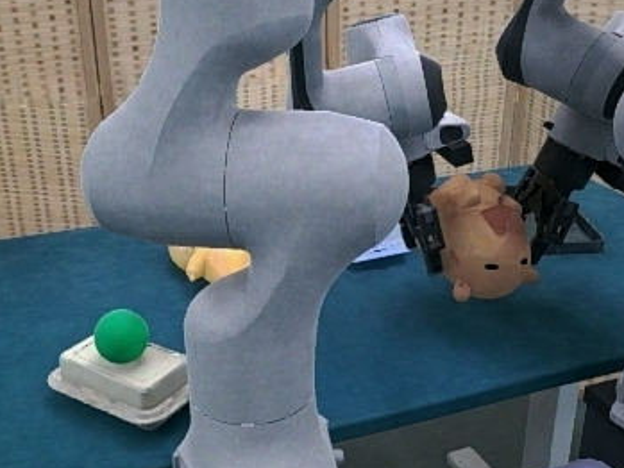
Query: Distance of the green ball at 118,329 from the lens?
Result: 883 millimetres
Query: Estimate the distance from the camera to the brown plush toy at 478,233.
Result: 1014 millimetres
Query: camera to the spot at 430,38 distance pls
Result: 1839 millimetres
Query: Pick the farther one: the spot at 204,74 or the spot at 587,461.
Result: The spot at 587,461
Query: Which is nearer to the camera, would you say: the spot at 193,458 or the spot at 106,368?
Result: The spot at 193,458
